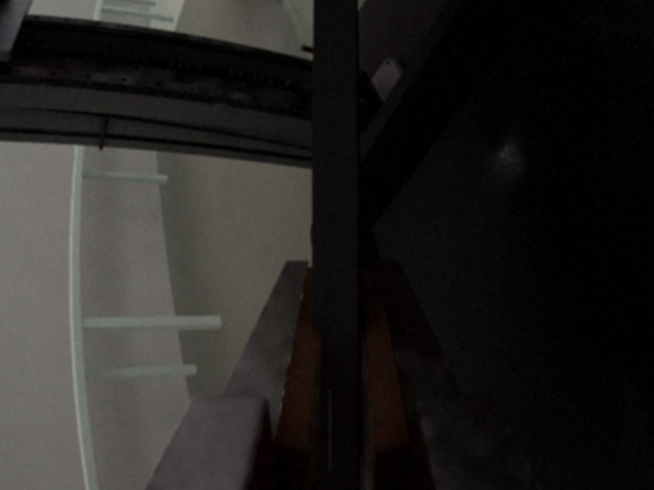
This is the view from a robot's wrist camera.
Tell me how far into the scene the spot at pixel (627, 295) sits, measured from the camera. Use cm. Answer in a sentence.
The spot at pixel (627, 295) appears at a camera distance of 17.1 cm.
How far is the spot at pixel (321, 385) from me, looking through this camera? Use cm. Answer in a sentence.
From the viewpoint of this photo, the spot at pixel (321, 385) is 5.9 cm away.
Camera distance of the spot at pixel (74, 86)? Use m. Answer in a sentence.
The spot at pixel (74, 86) is at a depth of 0.462 m.
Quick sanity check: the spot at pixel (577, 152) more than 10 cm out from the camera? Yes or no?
yes
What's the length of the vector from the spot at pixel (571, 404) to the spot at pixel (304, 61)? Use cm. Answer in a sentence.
The distance separating the spot at pixel (571, 404) and the spot at pixel (304, 61) is roughly 61.2 cm.
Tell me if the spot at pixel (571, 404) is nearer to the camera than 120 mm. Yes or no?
no
